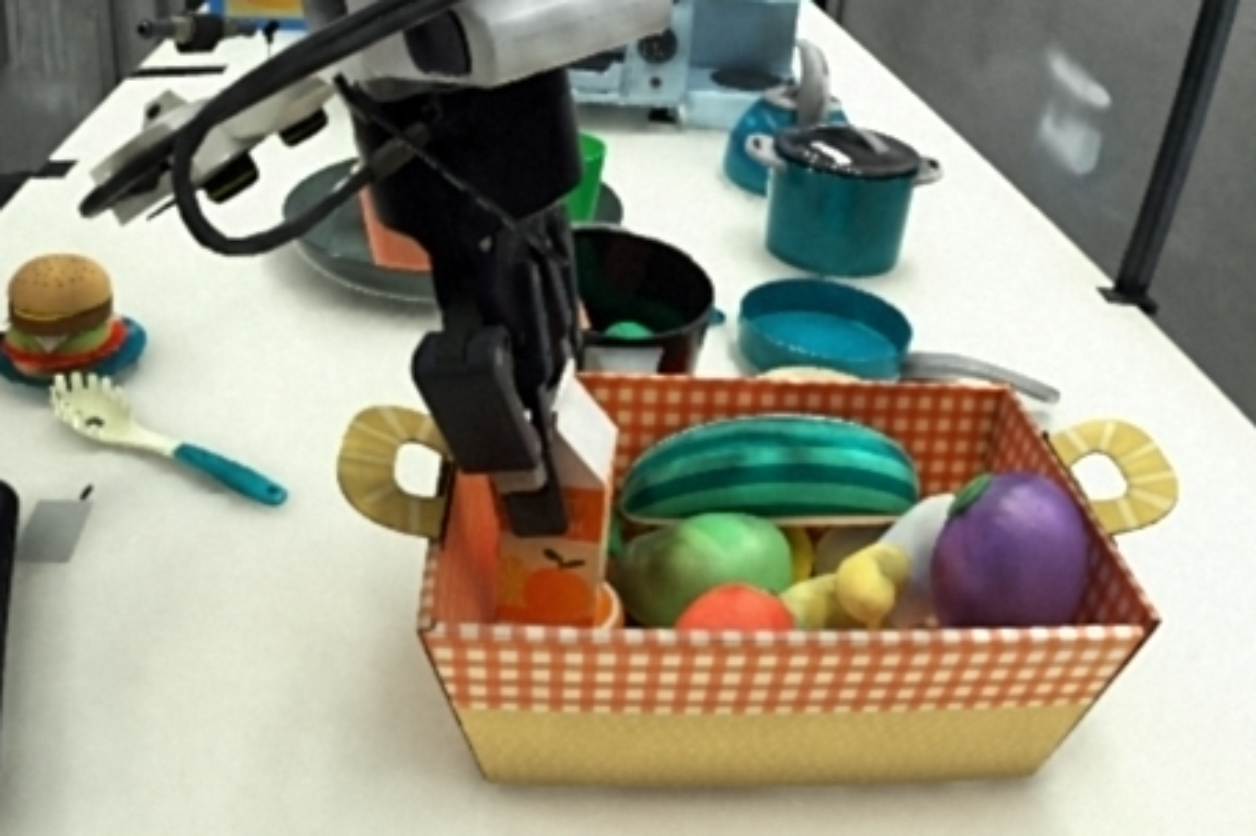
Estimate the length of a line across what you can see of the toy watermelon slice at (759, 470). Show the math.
Physical size ≈ 12.5 cm
Endpoints: (630, 470), (916, 470)
Size in the image = 916 - 630 = 286 px
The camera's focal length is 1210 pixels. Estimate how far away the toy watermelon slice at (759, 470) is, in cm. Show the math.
Distance = focal length * physical size / size in the image = 1210 * 12.5 / 286 = 52.9 cm
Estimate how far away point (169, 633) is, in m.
0.492
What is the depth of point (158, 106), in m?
0.351
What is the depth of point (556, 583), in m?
0.464
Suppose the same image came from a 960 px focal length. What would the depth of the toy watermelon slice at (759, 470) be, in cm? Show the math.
Distance = focal length * physical size / size in the image = 960 * 12.5 / 286 = 42.0 cm
